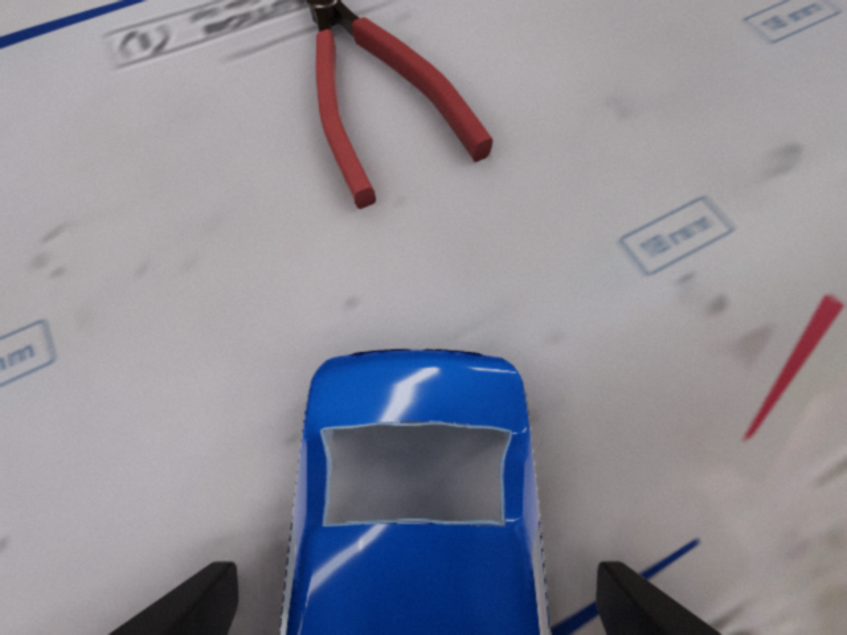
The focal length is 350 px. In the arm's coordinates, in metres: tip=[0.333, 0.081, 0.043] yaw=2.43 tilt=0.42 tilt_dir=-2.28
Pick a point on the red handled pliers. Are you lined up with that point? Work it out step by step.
Red handled pliers: at (385, 41)
Going straight down, the gripper lands at: (418, 559)
Error right in the picture ≈ -0.012 m
Error up in the picture ≈ 0.159 m
Picture right, in the arm's axes = (cos(yaw), sin(yaw)) = (cos(2.43), sin(2.43)) = (-0.757, 0.653)
Picture up, in the arm's axes = (-sin(yaw), cos(yaw)) = (-0.653, -0.757)
Move = error right × picture right + error up × picture up = -0.012 × (-0.757, 0.653) + 0.159 × (-0.653, -0.757) = (-0.095, -0.128) m
Target = tip + move = (0.333, 0.081) + (-0.095, -0.128) = (0.238, -0.047) m
Length of the move = √((-0.095)² + (-0.128)²) = 0.159 m
Lined up (within 0.02 m)? 0.159 ≥ 0.02, so no
